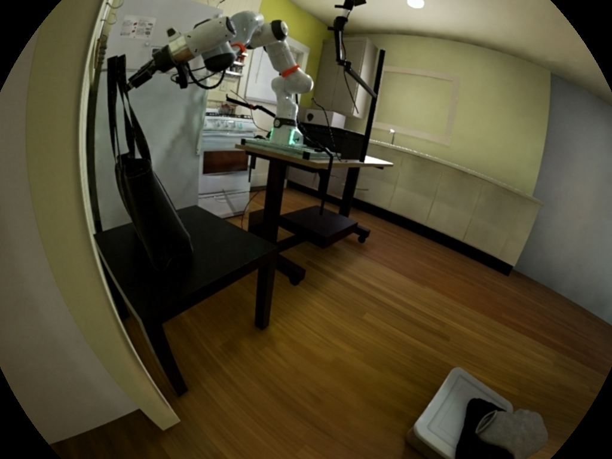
Q1. Relative to the camera, is the black bag at pixel (140, 193) farther off than the side table at pixel (198, 277)?
A. No
B. Yes
A1. A

Q2. Camera-to-spot at pixel (237, 216) range?
A. 4061 mm
B. 2158 mm
A2. B

Q3. Which is closer to the camera if you compare the spot at pixel (141, 111) and the spot at pixel (166, 386)?
A. the spot at pixel (141, 111)
B. the spot at pixel (166, 386)
A3. B

Q4. Nearer to camera: the spot at pixel (388, 339), or the spot at pixel (386, 288)?
A. the spot at pixel (386, 288)
B. the spot at pixel (388, 339)
A4. B

Q5. Report the depth value at the spot at pixel (246, 358).
A. 1620 mm
B. 843 mm
C. 229 mm
D. 439 mm
A5. B

